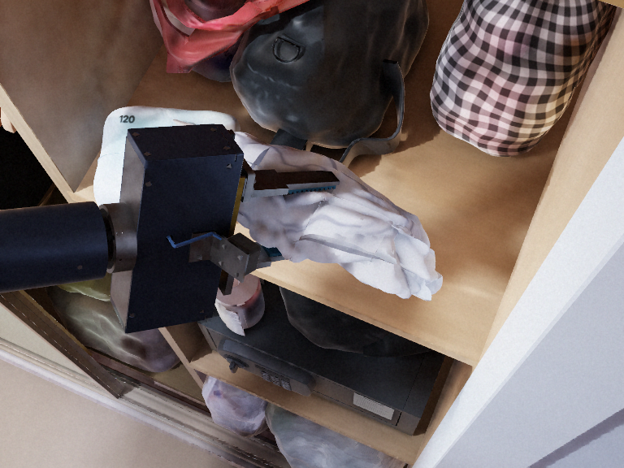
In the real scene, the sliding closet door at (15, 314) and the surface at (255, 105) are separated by 27.3in, point to point.
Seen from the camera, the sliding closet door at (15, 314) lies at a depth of 53.4in.
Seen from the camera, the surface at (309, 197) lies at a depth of 26.8in.
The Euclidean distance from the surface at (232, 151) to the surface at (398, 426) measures 40.9in.
